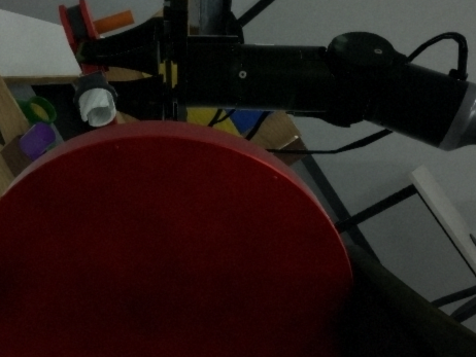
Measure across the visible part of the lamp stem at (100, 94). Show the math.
Real size ≈ 3.2 cm
Edges: (74, 95), (116, 94)
Apparent size = √((116 − 74)² + (95 − 94)²) = 42 px
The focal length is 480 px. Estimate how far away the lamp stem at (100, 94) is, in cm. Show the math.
Distance = focal length × real size / apparent size = 480 × 3.2 / 42 = 36.6 cm
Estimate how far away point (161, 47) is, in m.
0.39
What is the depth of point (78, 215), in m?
0.10
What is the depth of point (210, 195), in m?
0.10
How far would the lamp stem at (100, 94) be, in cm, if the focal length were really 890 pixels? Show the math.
Distance = focal length × real size / apparent size = 890 × 3.2 / 42 = 67.8 cm
